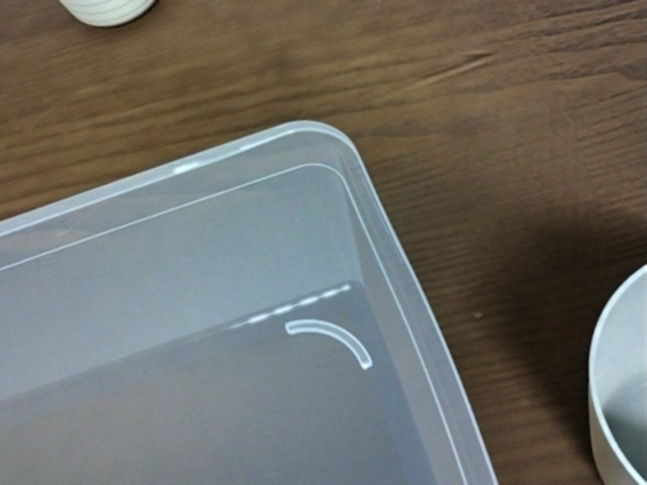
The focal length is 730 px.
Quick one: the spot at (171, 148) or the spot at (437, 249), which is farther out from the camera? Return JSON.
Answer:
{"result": "spot at (171, 148)"}
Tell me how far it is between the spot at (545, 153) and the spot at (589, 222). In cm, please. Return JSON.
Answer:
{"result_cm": 3.7}
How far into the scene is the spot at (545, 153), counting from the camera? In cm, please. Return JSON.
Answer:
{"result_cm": 31.3}
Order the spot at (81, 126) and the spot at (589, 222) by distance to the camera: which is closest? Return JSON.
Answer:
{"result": "spot at (589, 222)"}
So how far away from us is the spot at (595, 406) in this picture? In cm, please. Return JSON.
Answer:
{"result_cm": 18.0}
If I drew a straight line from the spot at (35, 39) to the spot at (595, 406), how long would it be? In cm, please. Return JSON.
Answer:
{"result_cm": 35.8}
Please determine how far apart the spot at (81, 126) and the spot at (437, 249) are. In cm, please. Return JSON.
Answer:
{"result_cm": 19.4}
